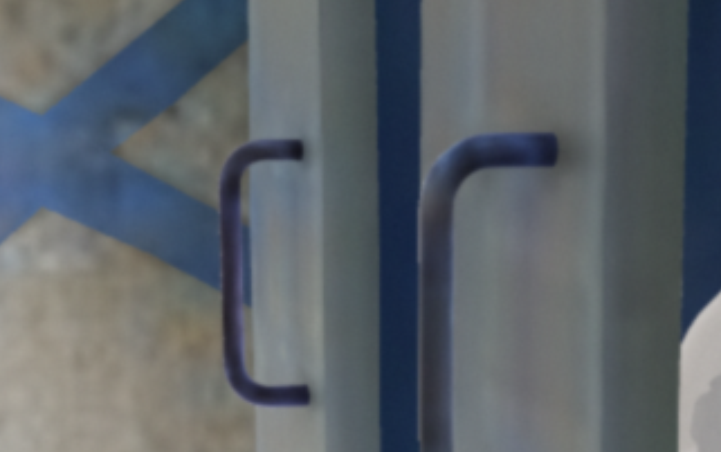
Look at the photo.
Estimate how far the point at [10, 228] lies from the point at [342, 86] in the physical scene. [m] Number only.
0.265
How far back from the lens is the point at [207, 214]? [m] Number only.
0.833
Which object, the point at [10, 228] or the point at [373, 118], has more distance to the camera?
point at [10, 228]
What's the as-the-crow-flies distance from the point at [373, 118] to the point at [236, 322]? [m] Number only.
0.089
Measure the straight-line distance from the point at [286, 201] to the point at [207, 214]. [m] Number only.
0.175
Tell me the distance between the camera and the point at [286, 201]. [m] Number only.
0.664
What depth does the camera see the point at [342, 86] at? [m] Number only.
0.603
Let me know the depth of the point at [236, 322]. [m] Number only.
0.626
